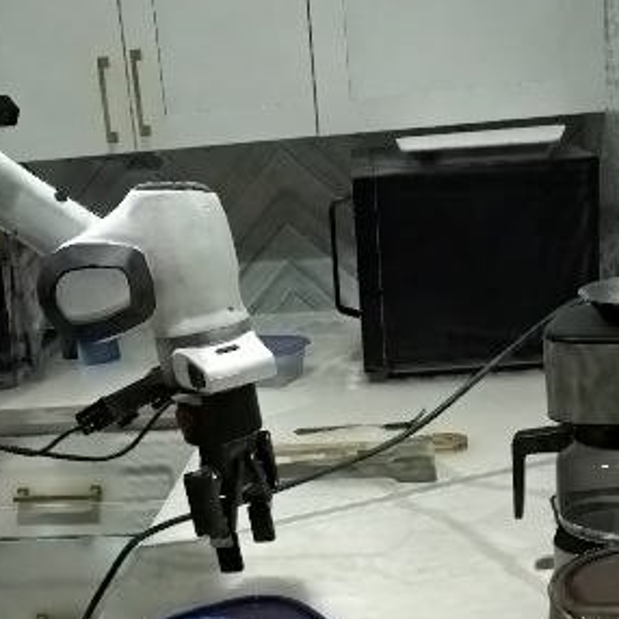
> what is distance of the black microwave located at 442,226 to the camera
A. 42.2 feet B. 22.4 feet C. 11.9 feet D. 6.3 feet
D
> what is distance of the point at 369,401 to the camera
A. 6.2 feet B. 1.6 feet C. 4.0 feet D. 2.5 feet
A
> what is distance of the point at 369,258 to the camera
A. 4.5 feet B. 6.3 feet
B
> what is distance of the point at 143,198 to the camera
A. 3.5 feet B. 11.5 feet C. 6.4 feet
A
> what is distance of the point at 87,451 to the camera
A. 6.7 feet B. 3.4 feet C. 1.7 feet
A
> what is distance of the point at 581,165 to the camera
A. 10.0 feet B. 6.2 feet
B
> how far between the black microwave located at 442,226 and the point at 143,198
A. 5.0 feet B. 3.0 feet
B
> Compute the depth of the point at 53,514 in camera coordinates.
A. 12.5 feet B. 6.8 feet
B
